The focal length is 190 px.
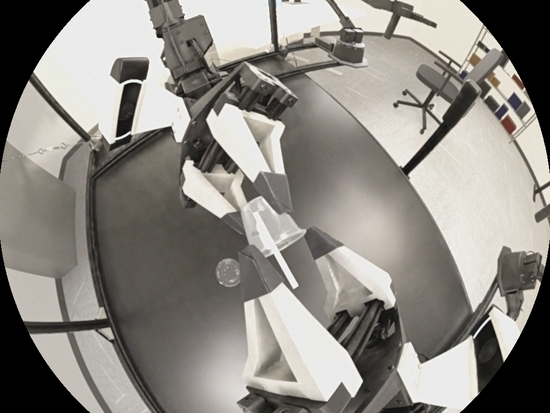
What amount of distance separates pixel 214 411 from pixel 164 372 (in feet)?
0.416

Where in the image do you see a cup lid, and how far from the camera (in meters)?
(231, 277), 0.297 meters

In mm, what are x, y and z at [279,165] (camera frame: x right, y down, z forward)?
(3, -29, 135)

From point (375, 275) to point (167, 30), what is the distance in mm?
338

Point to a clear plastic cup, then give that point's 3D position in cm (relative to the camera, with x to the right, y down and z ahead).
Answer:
(258, 220), at (-1.1, 0.9, 12.1)

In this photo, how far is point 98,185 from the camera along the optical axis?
39.0cm

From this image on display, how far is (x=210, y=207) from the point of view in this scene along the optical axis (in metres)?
0.153

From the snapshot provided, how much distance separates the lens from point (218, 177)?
0.177m

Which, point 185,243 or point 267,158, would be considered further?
point 185,243

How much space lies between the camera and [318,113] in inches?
16.52

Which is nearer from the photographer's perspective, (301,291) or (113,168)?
(301,291)

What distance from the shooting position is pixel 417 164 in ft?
1.045

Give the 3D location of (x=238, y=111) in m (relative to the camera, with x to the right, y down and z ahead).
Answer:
(-0.025, -0.064, 0.117)

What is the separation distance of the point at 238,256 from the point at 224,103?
0.254 m

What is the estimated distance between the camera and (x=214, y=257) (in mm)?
314

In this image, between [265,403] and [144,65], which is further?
[144,65]

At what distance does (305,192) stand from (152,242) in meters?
0.320

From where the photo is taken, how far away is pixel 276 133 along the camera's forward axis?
0.470ft

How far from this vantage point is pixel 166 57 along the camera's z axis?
0.156m
